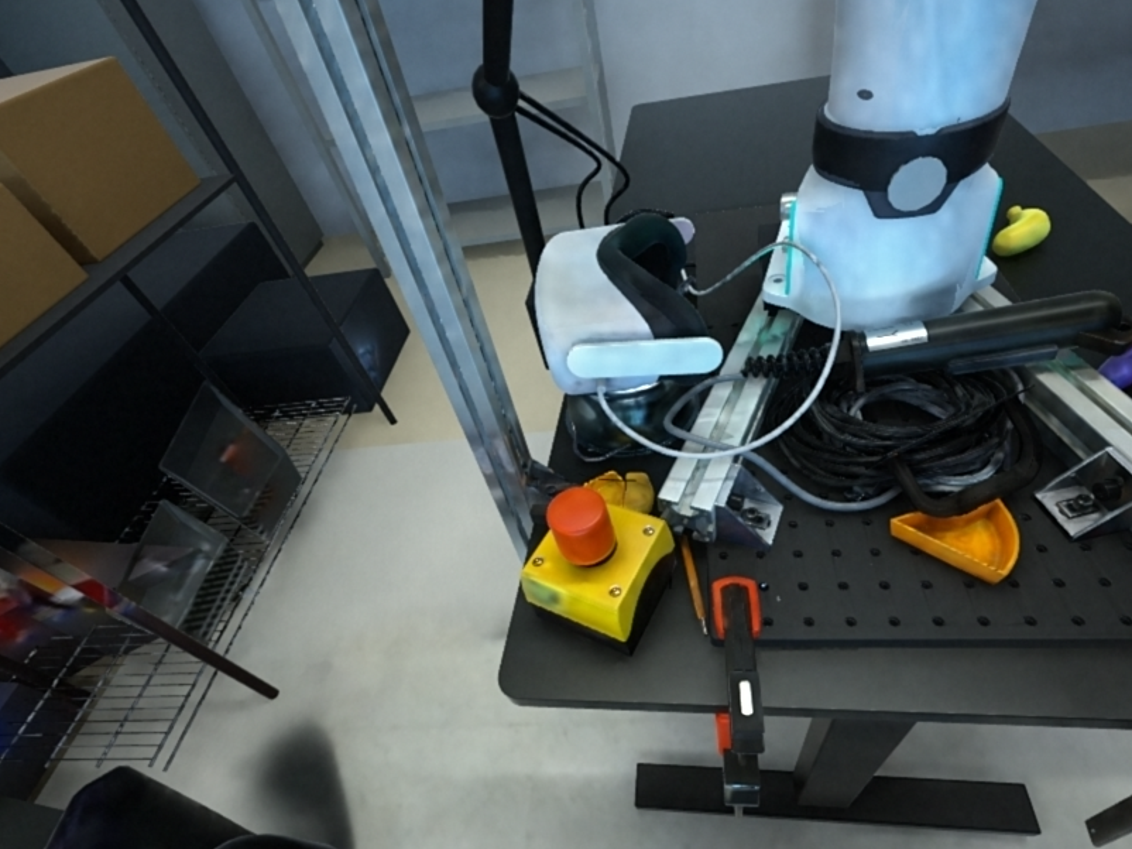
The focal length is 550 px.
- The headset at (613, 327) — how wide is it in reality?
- It's about 0.107 meters across.
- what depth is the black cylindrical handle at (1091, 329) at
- The camera is 0.387 meters from the black cylindrical handle at (1091, 329).
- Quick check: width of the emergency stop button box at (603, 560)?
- That'd be about 0.092 meters.
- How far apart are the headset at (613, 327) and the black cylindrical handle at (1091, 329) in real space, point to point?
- About 0.335 meters, straight-line.
